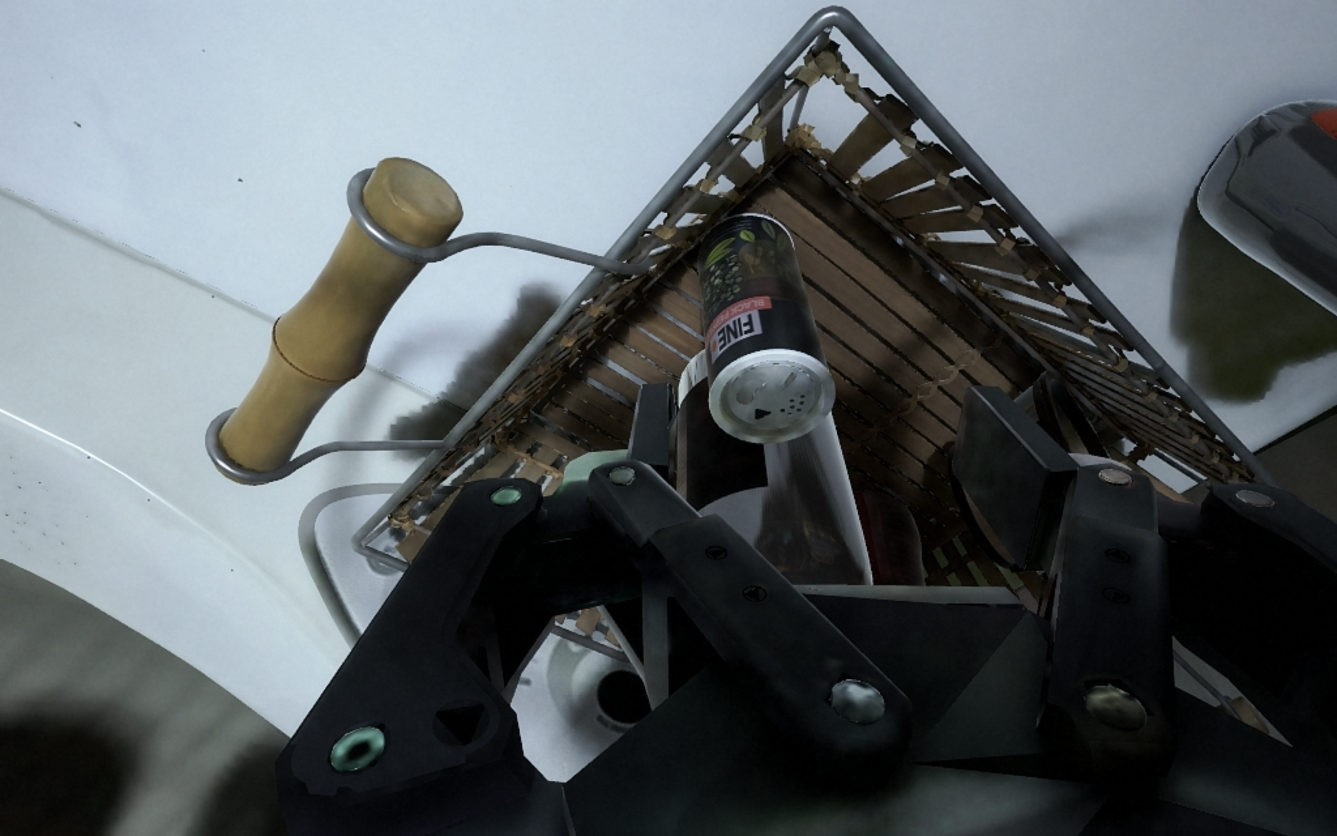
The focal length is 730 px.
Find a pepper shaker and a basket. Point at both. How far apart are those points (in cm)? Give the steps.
Pepper shaker: at (739, 260), depth ~ 27.0 cm
Basket: at (415, 203), depth ~ 14.7 cm
Offset in the image plane ~ 7.8 cm
Depth offset = 27.0 - 14.7 = 12.3 cm
Distance = sqrt(offset in the image plane**2 + depth offset**2) = sqrt(7.8**2 + 12.3**2) = 14.6 cm
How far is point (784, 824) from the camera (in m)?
0.069
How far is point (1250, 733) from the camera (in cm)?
7.9
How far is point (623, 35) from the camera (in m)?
0.260
